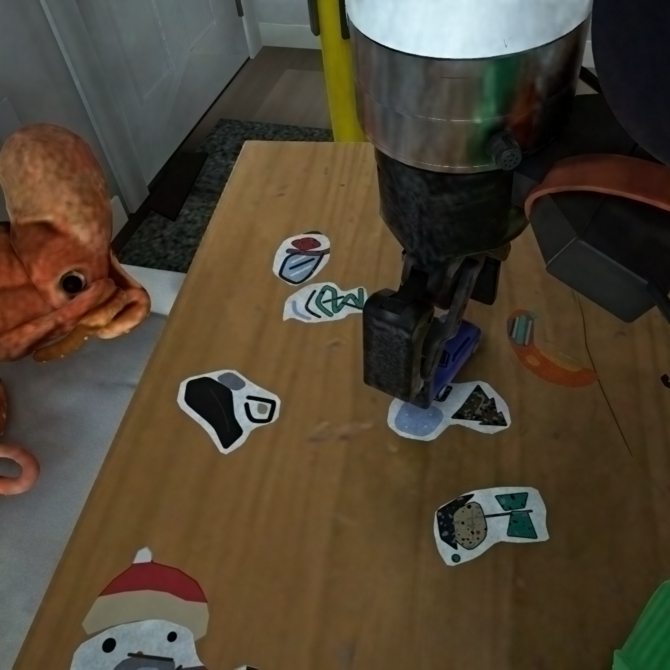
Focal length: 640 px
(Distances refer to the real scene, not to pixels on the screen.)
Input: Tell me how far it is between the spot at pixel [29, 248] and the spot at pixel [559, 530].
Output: Around 94 cm, point to point.
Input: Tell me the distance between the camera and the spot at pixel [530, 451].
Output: It's about 37 cm away.
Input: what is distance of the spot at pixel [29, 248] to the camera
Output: Maybe 101 cm.
